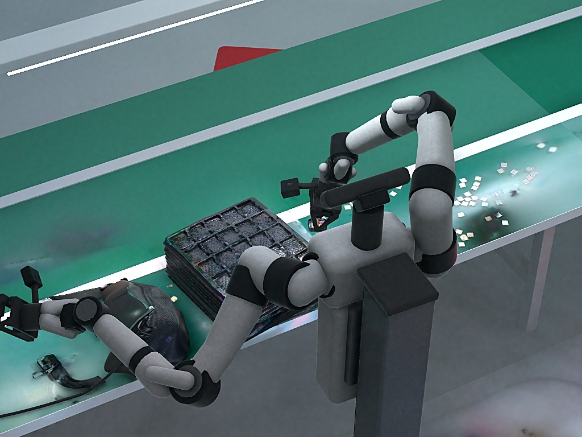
nearest pick (pixel column 204, row 399, pixel column 223, row 177)	pixel column 204, row 399
dist the black cord located at column 16, row 413 to pixel column 204, row 399 (m)	0.52
camera range to the black cord located at column 16, row 413 (m)	2.99
camera depth of pixel column 415, row 251 (m)	2.72
sensor-to-pixel column 337, row 350 distance (m)	2.78
depth to pixel column 264, row 145 (m)	3.69
pixel column 445, row 83 camera depth (m)	3.91
